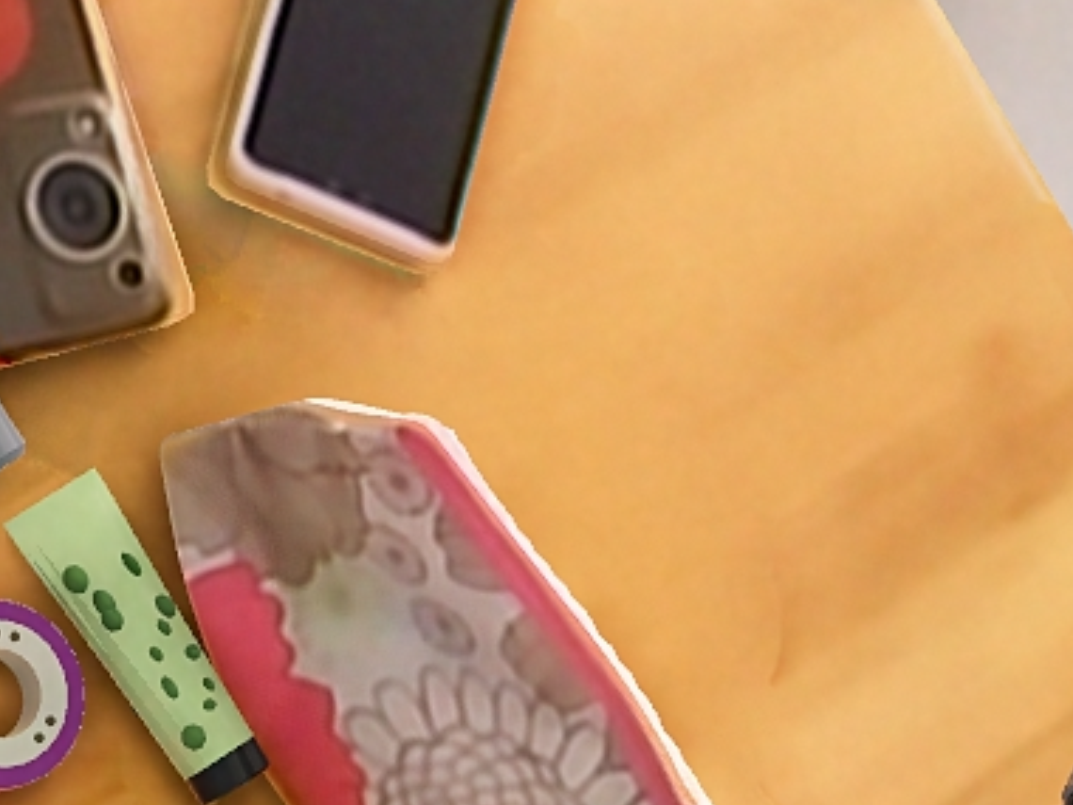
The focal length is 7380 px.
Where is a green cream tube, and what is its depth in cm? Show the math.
Pixel: (63, 552)
Endpoints: (48, 495), (222, 756)
Span in pixels = √((222 − 48)² + (756 − 495)²) = 314 px
Real span ≈ 8.9 cm
Distance = focal length × real span ÷ span in pixels = 7380 × 8.9 ÷ 314 = 209.2 cm
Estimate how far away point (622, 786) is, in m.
2.04
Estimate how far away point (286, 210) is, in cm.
212.4
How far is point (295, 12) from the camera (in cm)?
213.7
